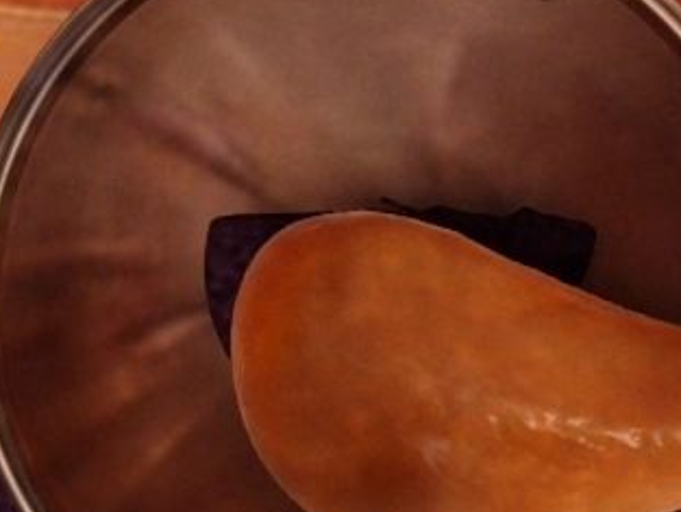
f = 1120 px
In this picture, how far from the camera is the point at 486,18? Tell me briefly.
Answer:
Approximately 14.6 cm.
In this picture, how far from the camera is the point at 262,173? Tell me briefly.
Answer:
Approximately 16.1 cm.
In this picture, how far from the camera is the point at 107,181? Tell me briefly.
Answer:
Approximately 14.9 cm.
